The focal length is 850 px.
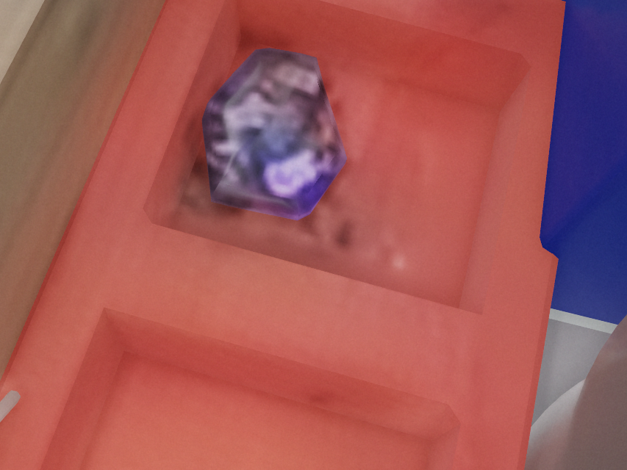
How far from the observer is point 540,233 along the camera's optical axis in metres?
0.153

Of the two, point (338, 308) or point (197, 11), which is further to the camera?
point (197, 11)

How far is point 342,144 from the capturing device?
0.170 m

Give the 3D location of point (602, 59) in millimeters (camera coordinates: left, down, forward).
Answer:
(-49, -30, 145)

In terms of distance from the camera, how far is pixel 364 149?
176 millimetres

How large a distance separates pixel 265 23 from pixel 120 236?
60 millimetres

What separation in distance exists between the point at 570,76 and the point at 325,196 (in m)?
0.052

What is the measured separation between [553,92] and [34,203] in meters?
0.099

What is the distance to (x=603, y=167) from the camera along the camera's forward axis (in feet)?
0.434

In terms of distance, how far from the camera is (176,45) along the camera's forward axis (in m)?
0.162

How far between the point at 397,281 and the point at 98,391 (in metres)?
0.059

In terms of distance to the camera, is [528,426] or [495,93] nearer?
[528,426]

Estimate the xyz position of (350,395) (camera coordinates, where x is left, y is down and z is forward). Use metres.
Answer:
(-0.006, 0.028, 0.146)

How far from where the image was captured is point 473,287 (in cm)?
15.8

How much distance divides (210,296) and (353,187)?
4.4 centimetres

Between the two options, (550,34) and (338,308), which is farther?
(550,34)

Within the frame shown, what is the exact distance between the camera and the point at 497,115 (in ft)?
0.600

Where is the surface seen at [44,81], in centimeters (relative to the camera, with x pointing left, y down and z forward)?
(3.9, -2.2, 12.3)

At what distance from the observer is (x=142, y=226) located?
0.481ft

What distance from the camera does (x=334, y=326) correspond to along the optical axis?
14.3cm

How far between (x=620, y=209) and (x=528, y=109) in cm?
3.6
